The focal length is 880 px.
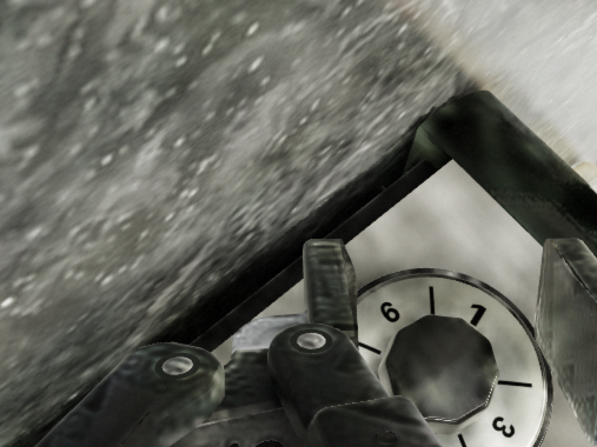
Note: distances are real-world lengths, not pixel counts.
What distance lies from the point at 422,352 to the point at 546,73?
0.132 meters

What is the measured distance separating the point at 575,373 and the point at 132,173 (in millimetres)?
80

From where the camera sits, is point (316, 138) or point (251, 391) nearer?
point (251, 391)

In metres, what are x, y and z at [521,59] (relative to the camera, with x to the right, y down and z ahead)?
(0.059, -0.043, 0.234)

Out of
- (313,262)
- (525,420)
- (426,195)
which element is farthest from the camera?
(426,195)

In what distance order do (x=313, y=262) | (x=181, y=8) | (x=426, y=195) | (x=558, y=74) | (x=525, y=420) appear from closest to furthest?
(x=181, y=8) < (x=313, y=262) < (x=525, y=420) < (x=426, y=195) < (x=558, y=74)

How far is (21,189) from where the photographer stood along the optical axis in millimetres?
111

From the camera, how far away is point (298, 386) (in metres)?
0.112

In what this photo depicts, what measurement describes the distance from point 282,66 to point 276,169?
0.115 ft

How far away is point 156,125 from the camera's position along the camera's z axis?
0.403 feet

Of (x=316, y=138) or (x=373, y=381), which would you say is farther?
(x=316, y=138)

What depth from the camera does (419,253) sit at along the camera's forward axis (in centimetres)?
19.4

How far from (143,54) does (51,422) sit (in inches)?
4.32

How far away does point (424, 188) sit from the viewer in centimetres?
20.0

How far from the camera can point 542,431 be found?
0.569 feet

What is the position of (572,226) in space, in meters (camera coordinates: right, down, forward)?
(0.062, 0.001, 0.200)

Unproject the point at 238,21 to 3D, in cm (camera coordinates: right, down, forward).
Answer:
(-0.8, -2.7, 11.7)

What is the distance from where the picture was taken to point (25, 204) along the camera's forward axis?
11.4 cm

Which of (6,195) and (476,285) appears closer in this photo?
(6,195)

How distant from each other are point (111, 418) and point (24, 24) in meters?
0.047

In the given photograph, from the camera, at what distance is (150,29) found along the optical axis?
104mm

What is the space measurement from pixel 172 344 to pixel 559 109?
24.3 cm

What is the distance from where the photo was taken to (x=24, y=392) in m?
0.165
